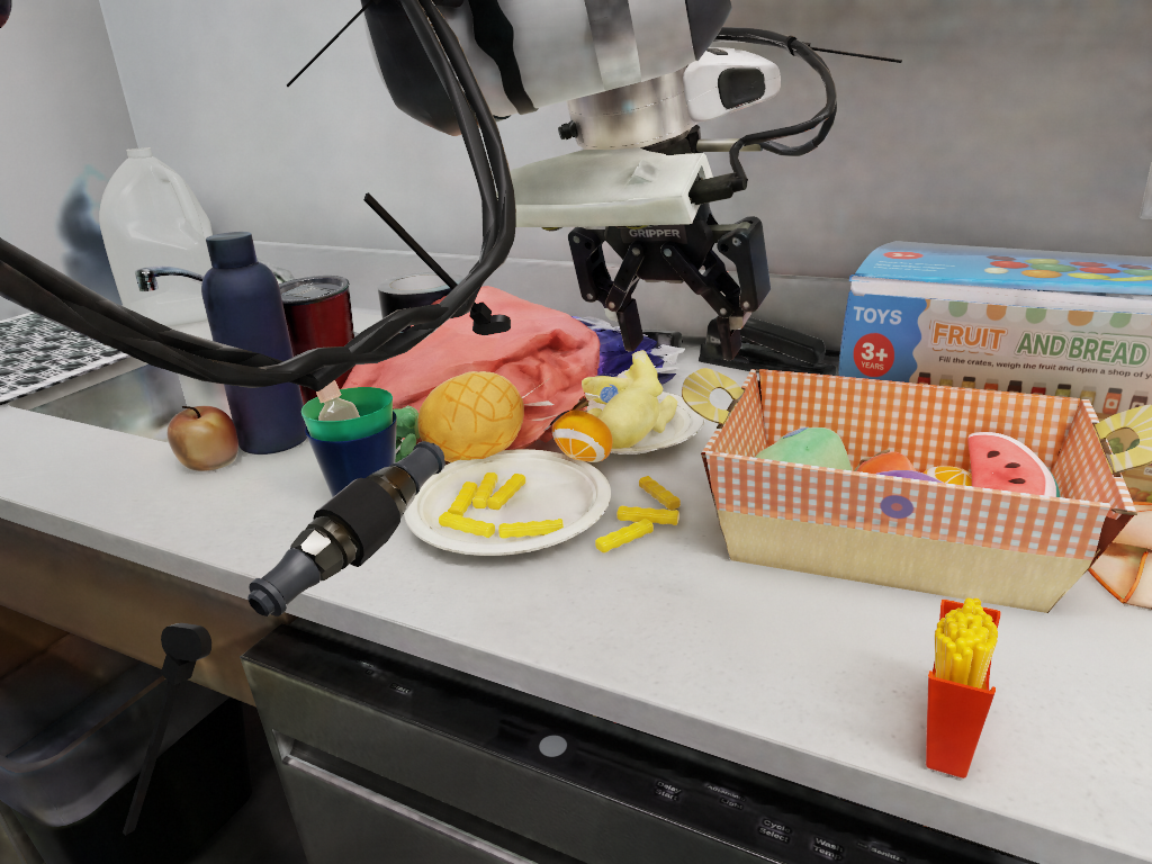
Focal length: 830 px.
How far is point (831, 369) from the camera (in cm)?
96.6
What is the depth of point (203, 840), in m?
1.460
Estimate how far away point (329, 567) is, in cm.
20.4
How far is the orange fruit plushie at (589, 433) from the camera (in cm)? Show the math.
Real size ≈ 5.5 cm
Edge pixels: (568, 410), (609, 454)
Size in pixels = sqrt((609 - 568)^2 + (454 - 410)^2) = 60 px
Distance from the camera = focal length * real size / size in pixels = 830 * 5.5 / 60 = 76.1 cm
